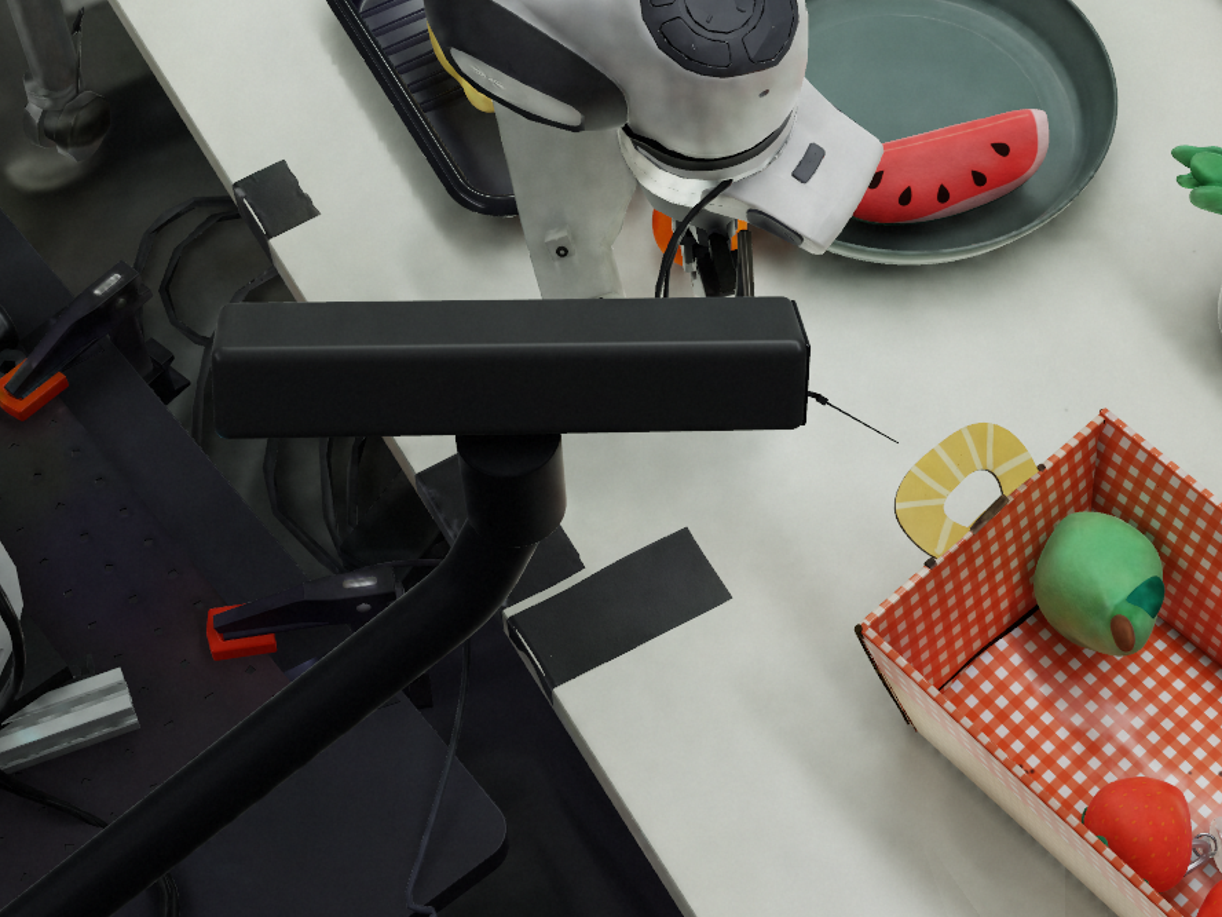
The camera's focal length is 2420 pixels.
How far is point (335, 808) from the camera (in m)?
1.250
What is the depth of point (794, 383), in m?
0.716
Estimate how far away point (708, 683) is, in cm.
123.8
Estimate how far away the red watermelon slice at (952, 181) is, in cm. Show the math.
Actual size ≈ 5.2 cm
Endpoints: (939, 128), (961, 214)
Size in the image = √((961 - 939)² + (214 - 128)²) = 89 px
Depth = focal length × actual size / size in the image = 2420 × 5.2 / 89 = 141.4 cm
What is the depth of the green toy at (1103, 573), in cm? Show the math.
Actual size ≈ 6.6 cm
Endpoints: (1077, 644), (1123, 520)
Size in the image = √((1123 - 1077)² + (644 - 520)²) = 132 px
Depth = focal length × actual size / size in the image = 2420 × 6.6 / 132 = 121.0 cm
